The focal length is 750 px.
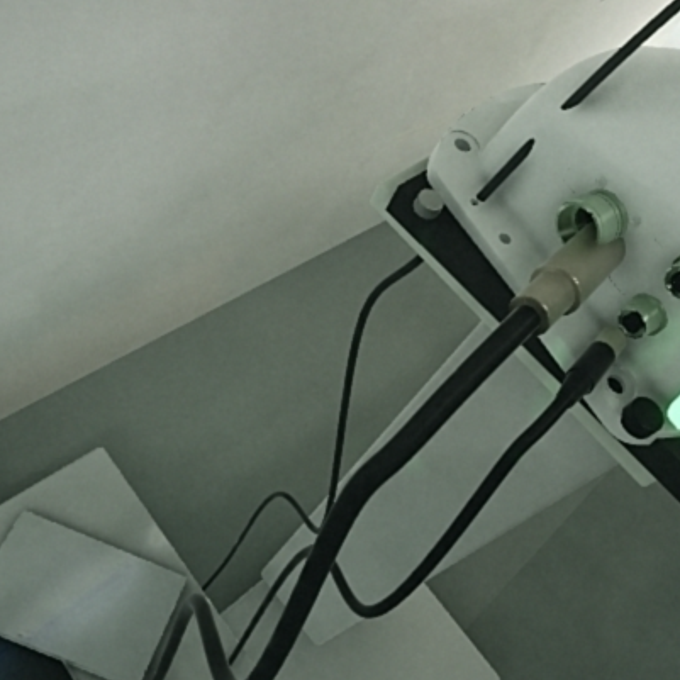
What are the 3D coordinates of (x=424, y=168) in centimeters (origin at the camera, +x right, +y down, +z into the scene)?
(4.2, -8.5, 36.2)

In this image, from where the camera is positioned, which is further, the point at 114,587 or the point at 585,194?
the point at 114,587

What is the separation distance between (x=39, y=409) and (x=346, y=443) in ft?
1.23

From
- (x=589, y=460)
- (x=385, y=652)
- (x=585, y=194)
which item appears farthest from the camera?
(x=385, y=652)

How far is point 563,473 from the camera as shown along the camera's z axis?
409 mm

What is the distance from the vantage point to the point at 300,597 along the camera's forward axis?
0.983 ft

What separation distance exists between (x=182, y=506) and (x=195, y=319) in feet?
0.84

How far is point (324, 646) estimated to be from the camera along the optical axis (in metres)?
0.85

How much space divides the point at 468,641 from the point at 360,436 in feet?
0.91

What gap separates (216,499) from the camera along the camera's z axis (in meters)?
0.92

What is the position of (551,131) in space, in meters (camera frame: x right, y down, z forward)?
(0.088, -0.087, 0.300)

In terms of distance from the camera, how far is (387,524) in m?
0.59

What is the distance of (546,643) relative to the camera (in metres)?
0.94

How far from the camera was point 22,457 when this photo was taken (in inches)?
34.68

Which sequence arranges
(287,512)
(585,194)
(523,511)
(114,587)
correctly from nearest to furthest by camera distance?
(585,194), (523,511), (114,587), (287,512)

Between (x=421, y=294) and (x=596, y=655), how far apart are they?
0.54 metres

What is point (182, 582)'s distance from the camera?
0.76m

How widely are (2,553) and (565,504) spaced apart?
2.300 feet

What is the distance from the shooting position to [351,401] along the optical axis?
1.04 m

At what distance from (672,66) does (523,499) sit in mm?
259

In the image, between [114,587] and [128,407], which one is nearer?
[114,587]

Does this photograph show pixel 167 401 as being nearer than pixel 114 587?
No

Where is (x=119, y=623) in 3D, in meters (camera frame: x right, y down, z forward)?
(-0.198, 0.254, 0.723)
